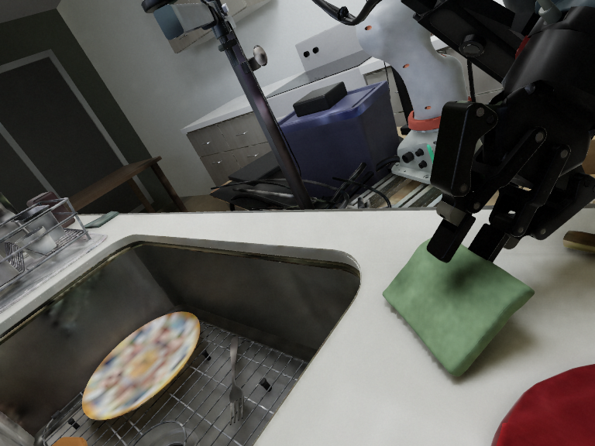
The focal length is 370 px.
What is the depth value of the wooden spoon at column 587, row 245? Close to 28.5 centimetres.
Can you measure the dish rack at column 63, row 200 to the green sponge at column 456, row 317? It's about 100.6 centimetres.
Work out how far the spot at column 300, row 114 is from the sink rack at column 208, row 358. Estimated: 66.5 centimetres.
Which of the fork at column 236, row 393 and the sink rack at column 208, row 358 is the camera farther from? The sink rack lies farther out.
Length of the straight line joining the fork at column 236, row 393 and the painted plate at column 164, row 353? Approximately 26.1 centimetres.
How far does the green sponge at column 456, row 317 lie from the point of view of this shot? It's about 26.2 centimetres away.
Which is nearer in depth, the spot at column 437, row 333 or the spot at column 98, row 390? The spot at column 437, row 333 is the nearer one.
